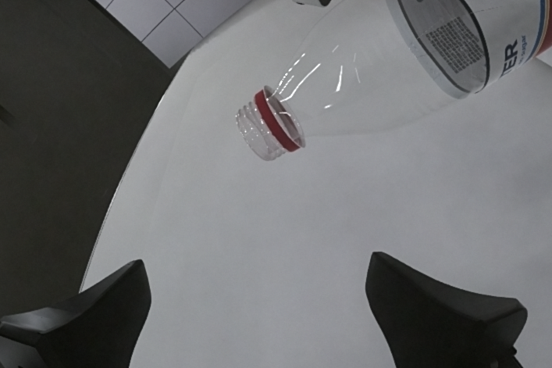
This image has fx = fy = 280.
Along the gripper's own axes, the spot at (x=278, y=298) is offset from the fingertips by 2.4 cm right, 11.1 cm down and 12.1 cm forward.
Moving straight along its axis, the tool tip reaches the level of the spot at (x=346, y=347) after 4.5 cm.
Along its own axes, the gripper should go toward the spot at (x=346, y=347) by 7.3 cm right and 10.7 cm down.
